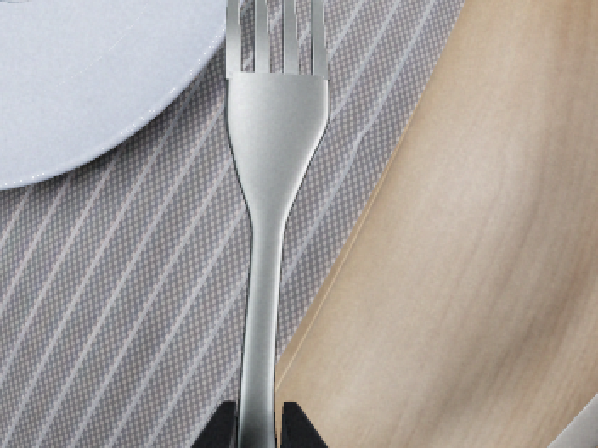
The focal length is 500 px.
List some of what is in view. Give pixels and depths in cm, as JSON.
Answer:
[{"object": "silver fork", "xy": [287, 121], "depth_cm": 10.9}]

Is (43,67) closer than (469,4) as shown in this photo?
Yes

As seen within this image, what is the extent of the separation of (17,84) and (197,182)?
0.085 metres

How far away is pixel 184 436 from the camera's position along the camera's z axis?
0.558 ft

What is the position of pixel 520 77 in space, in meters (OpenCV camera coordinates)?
(0.094, -0.061, 0.191)

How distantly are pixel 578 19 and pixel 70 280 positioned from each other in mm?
247

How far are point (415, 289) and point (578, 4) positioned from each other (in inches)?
6.17

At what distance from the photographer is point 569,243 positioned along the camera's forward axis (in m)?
0.188

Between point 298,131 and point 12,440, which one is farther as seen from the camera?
point 12,440

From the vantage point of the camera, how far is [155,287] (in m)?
0.173

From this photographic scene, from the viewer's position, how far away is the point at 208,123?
17.8 cm

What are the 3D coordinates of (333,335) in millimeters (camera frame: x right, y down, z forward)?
(13, 40, 179)

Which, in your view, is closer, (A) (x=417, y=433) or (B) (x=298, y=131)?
(B) (x=298, y=131)

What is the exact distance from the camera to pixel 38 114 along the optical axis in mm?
167

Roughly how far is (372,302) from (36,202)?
0.132 meters

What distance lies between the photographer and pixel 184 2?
0.564ft

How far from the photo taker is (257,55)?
0.362 ft

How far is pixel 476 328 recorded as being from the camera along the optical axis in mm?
183
